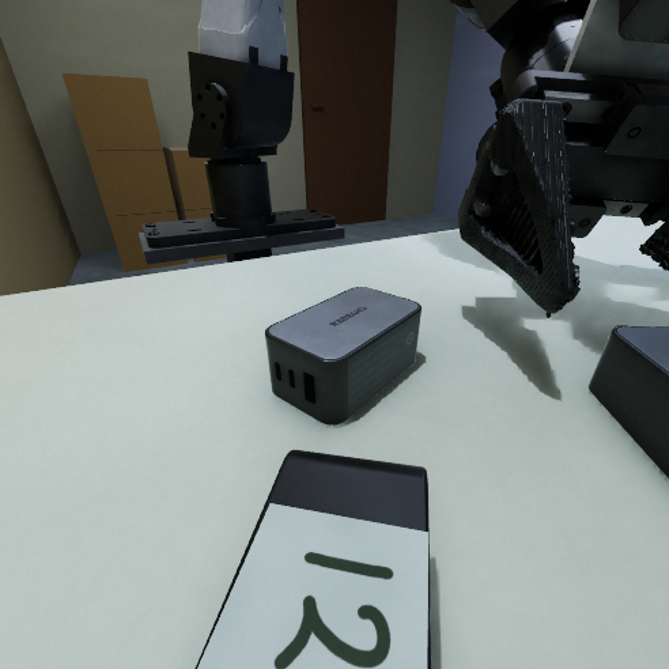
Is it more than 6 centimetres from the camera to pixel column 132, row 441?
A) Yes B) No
A
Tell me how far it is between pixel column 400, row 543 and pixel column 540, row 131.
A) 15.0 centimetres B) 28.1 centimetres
A
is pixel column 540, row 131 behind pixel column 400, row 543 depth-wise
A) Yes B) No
A
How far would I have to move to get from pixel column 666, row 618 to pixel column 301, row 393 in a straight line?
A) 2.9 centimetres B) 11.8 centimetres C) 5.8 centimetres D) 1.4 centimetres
B
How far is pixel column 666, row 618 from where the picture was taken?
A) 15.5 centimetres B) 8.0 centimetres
B
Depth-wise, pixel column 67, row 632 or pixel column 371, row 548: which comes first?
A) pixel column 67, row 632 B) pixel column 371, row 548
B
